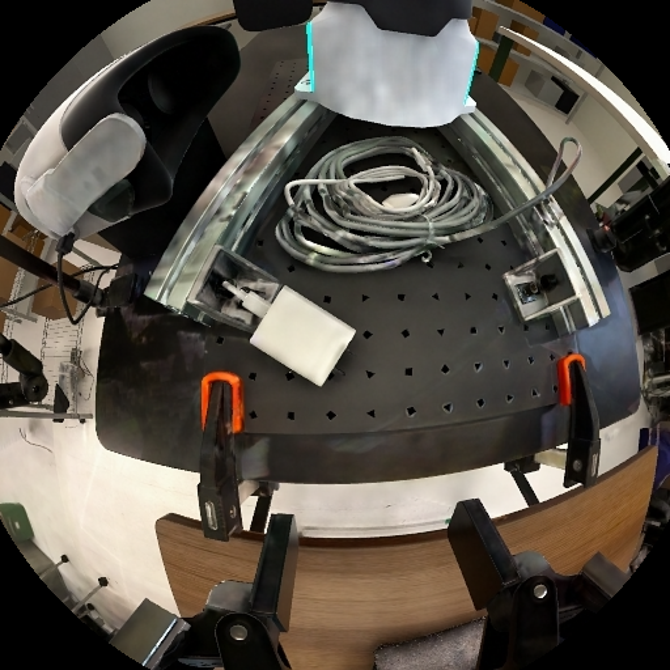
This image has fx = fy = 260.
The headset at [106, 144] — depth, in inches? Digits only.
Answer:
2.0
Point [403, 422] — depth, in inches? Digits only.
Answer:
6.1
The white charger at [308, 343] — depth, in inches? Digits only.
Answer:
5.6
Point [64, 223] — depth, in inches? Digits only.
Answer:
3.1
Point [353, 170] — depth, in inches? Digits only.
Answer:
8.1
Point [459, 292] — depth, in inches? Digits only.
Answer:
6.9
